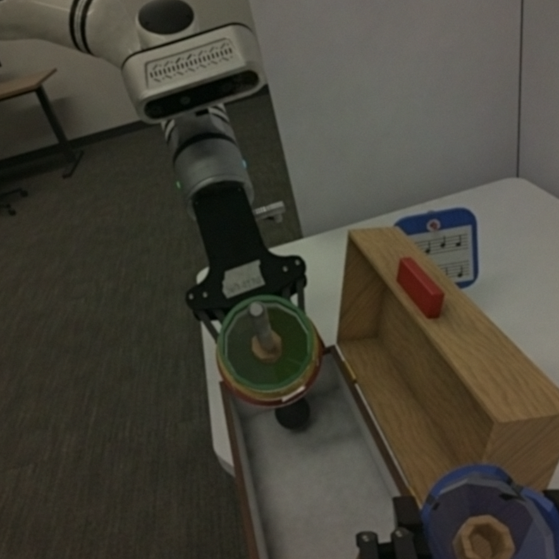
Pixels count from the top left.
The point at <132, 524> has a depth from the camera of 138.5 centimetres.
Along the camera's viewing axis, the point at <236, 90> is 36.6 centimetres out.
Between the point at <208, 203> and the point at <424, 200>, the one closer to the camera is the point at <208, 203>.
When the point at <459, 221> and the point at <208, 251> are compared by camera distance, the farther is the point at <459, 221>.
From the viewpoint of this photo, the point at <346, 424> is 42.5 centimetres away.
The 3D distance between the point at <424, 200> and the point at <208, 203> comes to 65.2 centimetres.
